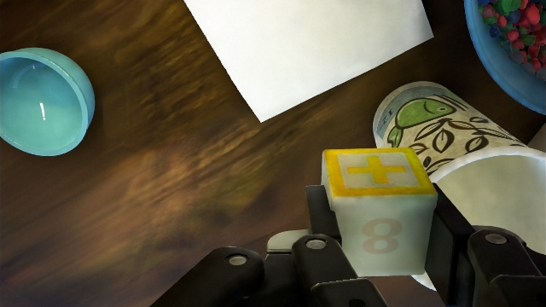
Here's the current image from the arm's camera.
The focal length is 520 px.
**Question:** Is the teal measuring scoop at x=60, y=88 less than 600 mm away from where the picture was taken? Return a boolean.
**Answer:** True

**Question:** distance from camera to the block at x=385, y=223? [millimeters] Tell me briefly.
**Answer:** Approximately 147 mm.

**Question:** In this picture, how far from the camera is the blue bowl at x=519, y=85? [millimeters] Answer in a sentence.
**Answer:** I'd say 274 mm.

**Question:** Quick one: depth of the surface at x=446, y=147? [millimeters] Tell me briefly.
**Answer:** Around 247 mm.

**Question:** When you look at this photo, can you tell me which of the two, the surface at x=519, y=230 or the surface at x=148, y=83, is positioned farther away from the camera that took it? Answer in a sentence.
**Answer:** That's the surface at x=148, y=83.

